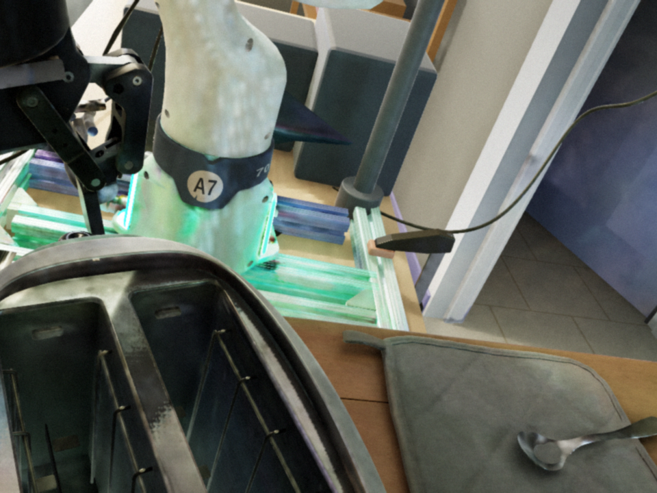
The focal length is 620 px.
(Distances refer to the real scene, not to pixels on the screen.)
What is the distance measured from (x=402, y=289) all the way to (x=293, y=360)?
23.27 inches

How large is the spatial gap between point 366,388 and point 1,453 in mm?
333

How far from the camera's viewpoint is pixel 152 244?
261 millimetres

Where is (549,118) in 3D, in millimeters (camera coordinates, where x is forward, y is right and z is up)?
(1606, 560, 325)

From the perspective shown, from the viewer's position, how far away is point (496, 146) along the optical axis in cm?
170.9

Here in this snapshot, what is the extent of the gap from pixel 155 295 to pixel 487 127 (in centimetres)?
164.2

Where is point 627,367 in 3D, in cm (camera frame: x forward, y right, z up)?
(59.7, 28.0, -11.3)

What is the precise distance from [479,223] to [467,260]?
0.449 feet

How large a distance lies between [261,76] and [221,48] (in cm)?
4.3

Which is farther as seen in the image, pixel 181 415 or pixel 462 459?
pixel 462 459

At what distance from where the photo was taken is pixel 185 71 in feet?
1.734

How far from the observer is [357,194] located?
0.878m

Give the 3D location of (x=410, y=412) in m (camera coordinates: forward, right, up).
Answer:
(0.464, 0.061, -0.124)

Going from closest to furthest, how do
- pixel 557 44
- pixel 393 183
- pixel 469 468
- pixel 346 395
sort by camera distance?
pixel 469 468
pixel 346 395
pixel 393 183
pixel 557 44

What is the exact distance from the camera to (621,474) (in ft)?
1.548

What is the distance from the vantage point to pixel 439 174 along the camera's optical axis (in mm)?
2046

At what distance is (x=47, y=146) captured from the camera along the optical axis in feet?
2.618

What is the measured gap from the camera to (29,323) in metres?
0.236

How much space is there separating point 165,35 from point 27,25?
310mm

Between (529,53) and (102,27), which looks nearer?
(102,27)

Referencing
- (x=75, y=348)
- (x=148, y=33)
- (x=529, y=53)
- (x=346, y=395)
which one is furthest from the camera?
(x=529, y=53)

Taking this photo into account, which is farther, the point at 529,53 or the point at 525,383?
the point at 529,53

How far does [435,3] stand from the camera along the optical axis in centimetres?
73.1
